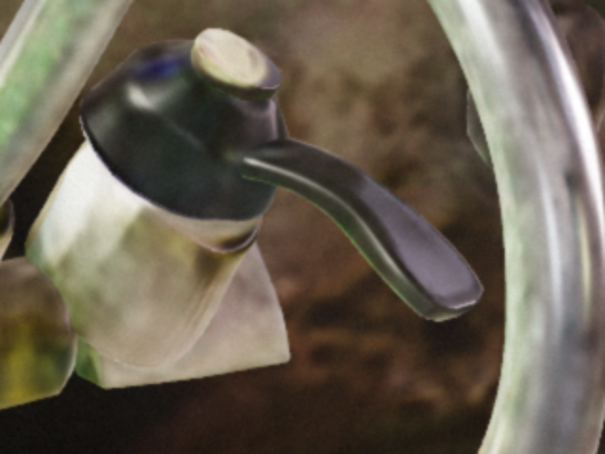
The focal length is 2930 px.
> Give me the depth of the spot at pixel (530, 420). [centimeters] Answer in JSON.
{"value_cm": 46.1}
> If I'm looking through this camera, how far away is the tap fixture seen at (182, 101) (centimeters)? Answer in JSON.
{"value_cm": 60.1}
> For this image, determine the depth of the chrome tap spout seen at (547, 362). [centimeters] Answer in JSON.
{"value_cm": 45.8}
> Find the depth of the spot at pixel (8, 142). [centimeters] Answer in JSON.
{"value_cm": 57.0}
> Who is nearer to the camera, the spot at pixel (517, 36) or the spot at pixel (222, 131)? Answer in JSON.
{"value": "spot at pixel (517, 36)"}
> What's the camera's distance to the spot at pixel (258, 292) (centimeters)? Answer in JSON.
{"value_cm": 66.2}
> the camera and the spot at pixel (573, 210) more than 30 cm apart? Answer in JSON.
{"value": true}
